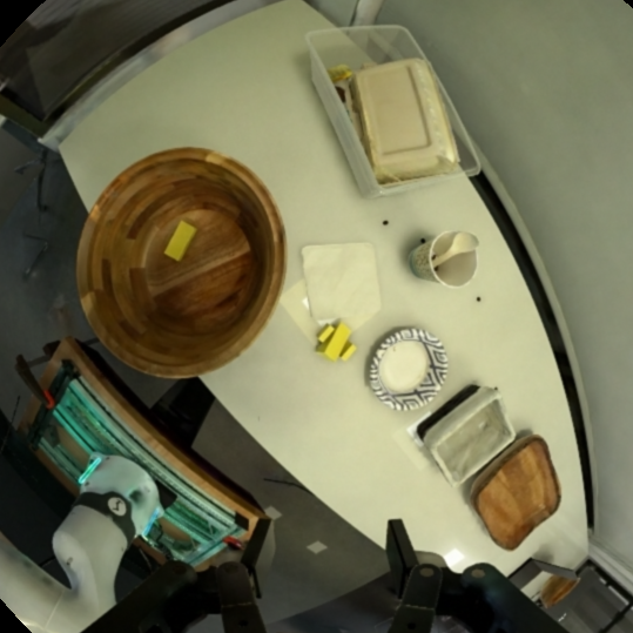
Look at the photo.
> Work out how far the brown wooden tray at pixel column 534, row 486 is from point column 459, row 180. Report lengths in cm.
88.4
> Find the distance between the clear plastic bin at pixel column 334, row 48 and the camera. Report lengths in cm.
38.9
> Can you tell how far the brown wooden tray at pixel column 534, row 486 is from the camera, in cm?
62.5
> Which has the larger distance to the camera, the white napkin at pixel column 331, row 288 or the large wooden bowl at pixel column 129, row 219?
white napkin
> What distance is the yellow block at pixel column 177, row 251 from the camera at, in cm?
44.4
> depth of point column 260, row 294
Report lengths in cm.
43.2
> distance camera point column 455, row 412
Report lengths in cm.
50.2
